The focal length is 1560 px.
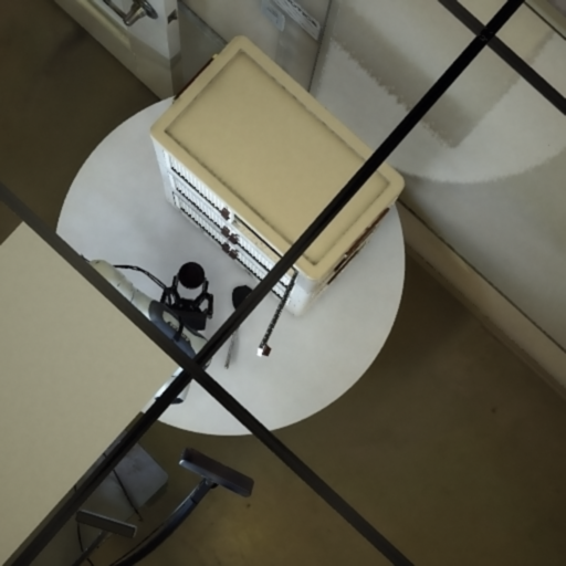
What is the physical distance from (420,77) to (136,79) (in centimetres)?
178.8

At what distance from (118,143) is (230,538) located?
131.6 centimetres

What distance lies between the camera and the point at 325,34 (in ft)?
11.42

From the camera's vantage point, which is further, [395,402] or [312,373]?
[395,402]

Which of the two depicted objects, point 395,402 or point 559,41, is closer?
point 559,41

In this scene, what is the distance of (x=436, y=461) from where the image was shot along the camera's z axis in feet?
15.54

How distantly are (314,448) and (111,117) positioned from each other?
47.15 inches

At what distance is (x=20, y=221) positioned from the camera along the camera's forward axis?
4.77 meters

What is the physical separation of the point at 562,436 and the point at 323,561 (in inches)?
32.46

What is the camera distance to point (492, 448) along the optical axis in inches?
186.99

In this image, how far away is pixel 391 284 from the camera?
4.06 metres

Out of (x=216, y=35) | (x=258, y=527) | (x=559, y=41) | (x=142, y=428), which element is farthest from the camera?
(x=258, y=527)

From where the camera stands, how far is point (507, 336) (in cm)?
469.3

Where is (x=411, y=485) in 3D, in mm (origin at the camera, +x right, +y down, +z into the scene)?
(391, 616, 4725)

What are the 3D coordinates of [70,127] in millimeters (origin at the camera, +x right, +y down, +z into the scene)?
(-659, -481, 4812)

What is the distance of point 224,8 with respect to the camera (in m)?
3.99

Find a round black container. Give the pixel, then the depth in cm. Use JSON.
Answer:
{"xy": [195, 272], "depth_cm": 390.0}

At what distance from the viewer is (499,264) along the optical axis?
4.01 metres
